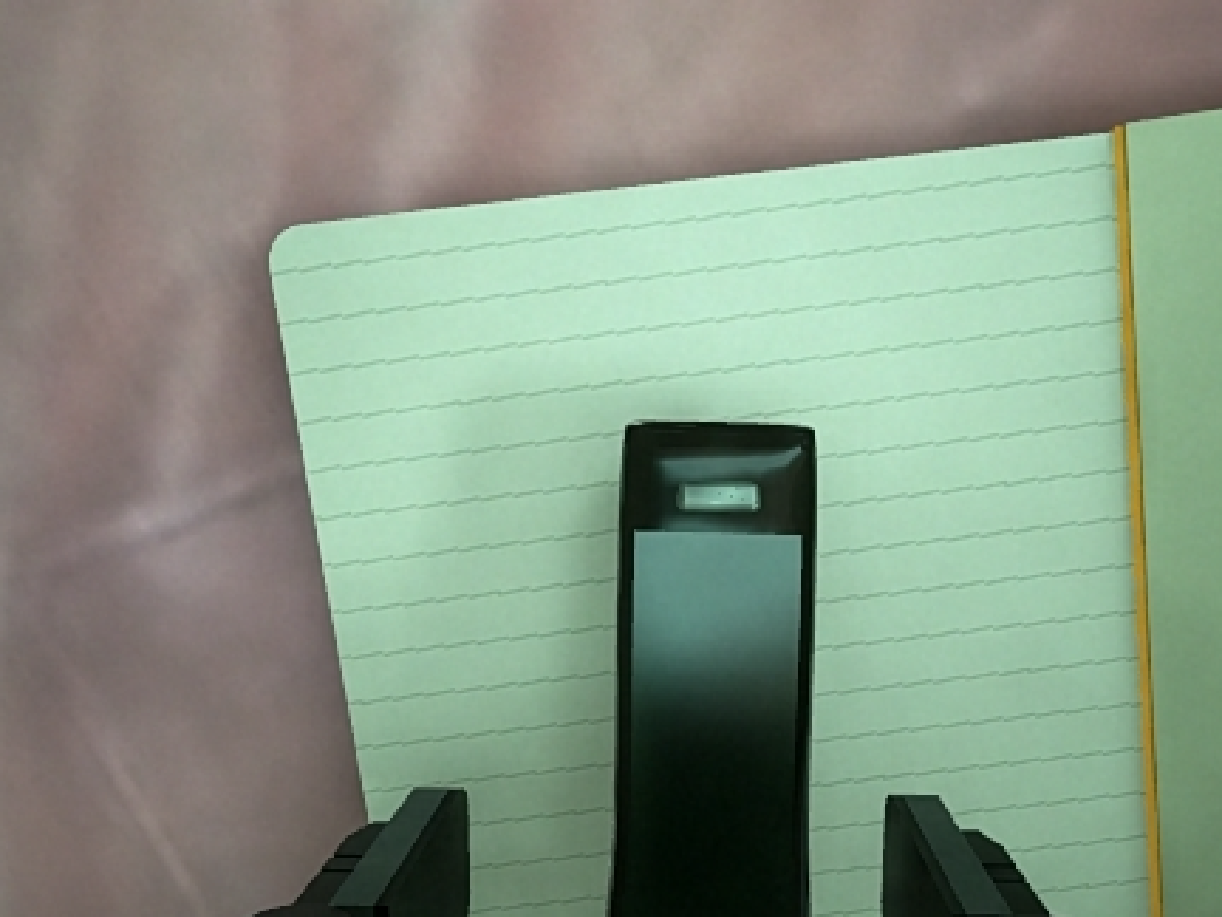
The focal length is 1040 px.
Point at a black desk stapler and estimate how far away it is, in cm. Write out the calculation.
Position in the image: (725, 748)
Opposite edges: (614, 752), (811, 753)
Span in pixels = √((811 - 614)² + (753 - 752)²) = 197 px
Physical span ≈ 2.5 cm
Depth = focal length × physical span / span in pixels = 1040 × 2.5 / 197 = 13.2 cm
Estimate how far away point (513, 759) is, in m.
0.179
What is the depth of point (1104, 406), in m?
0.169
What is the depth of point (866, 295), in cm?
16.6
